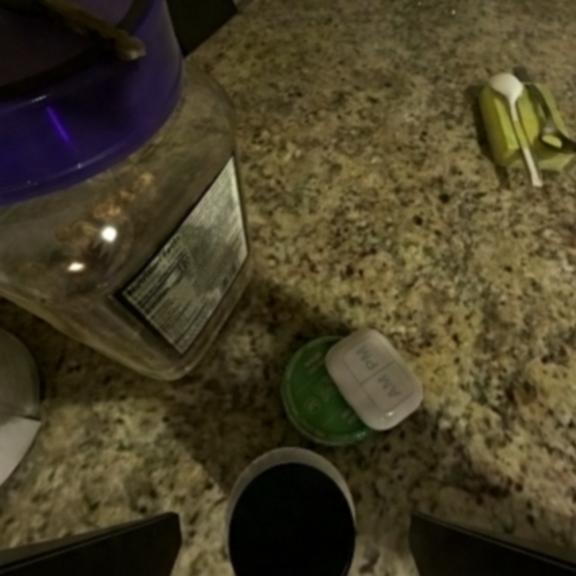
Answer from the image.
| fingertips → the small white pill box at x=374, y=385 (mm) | 104 |
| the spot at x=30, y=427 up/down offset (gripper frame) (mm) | 35 down |
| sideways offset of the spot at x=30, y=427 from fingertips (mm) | 166 left |
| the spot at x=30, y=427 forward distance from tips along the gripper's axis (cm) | 9.6 |
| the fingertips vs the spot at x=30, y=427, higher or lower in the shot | lower |
